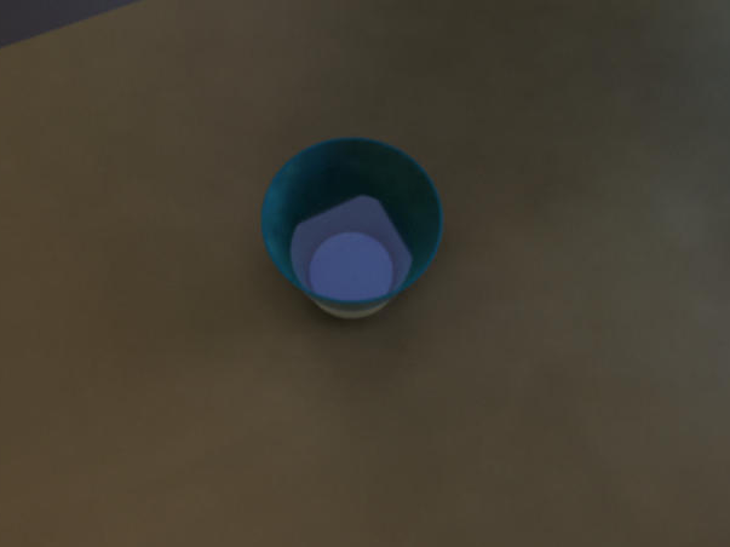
Operator: Planning a pinch grasp on the blue cup located at 332,230: how wide is it?
Robot: 8 centimeters
